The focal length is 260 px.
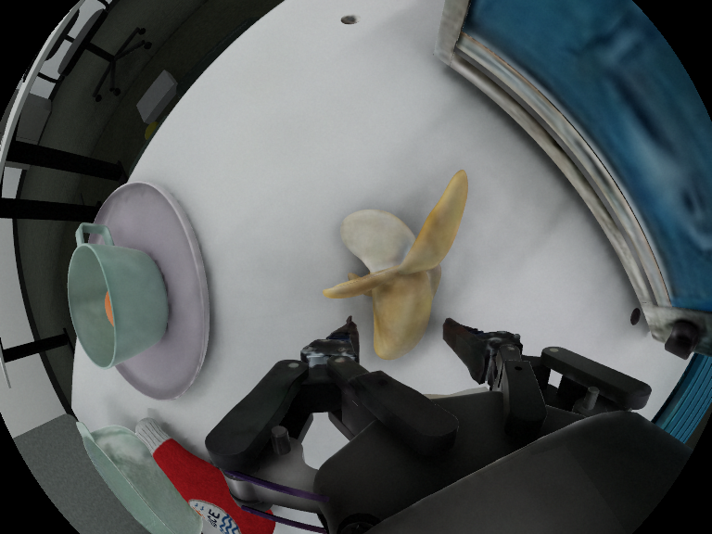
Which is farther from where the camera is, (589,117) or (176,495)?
(176,495)

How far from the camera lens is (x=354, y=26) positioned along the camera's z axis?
0.19 m

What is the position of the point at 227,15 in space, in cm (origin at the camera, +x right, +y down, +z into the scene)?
(-67.5, -132.3, 82.0)

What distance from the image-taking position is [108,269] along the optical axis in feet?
0.52

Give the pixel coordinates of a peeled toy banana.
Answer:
(387, 258)

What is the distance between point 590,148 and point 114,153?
185.3 centimetres

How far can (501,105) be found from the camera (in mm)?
166

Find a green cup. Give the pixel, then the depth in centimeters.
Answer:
[99,273], 21.3 centimeters

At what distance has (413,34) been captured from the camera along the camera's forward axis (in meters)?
0.19

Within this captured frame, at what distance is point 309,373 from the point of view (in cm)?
9.9

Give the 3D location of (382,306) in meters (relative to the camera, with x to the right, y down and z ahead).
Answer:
(0.017, 0.025, 0.168)

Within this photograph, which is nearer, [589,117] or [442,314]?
[589,117]

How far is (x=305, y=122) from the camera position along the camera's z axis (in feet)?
0.68

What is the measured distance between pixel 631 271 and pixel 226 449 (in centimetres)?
30.2

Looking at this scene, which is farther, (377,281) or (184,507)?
(184,507)

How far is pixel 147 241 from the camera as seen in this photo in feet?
0.78

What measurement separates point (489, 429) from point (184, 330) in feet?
0.93

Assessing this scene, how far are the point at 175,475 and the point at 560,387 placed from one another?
0.39m

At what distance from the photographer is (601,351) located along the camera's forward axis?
17.6cm
